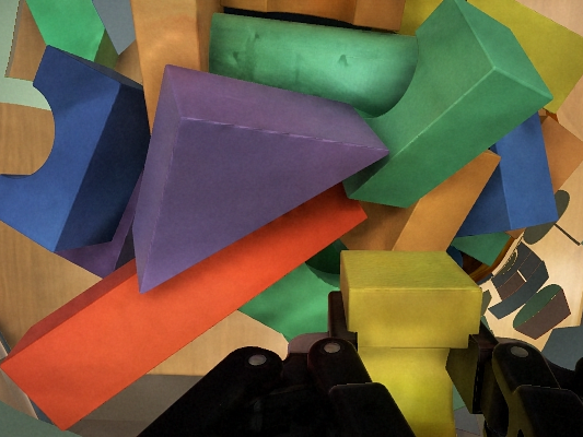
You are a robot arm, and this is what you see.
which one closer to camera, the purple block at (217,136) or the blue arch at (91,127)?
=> purple block
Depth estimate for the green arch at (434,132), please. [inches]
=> 6.3
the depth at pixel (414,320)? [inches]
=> 5.0
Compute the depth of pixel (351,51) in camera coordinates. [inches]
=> 7.2
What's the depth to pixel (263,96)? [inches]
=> 6.4
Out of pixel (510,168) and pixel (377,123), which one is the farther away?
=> pixel (510,168)
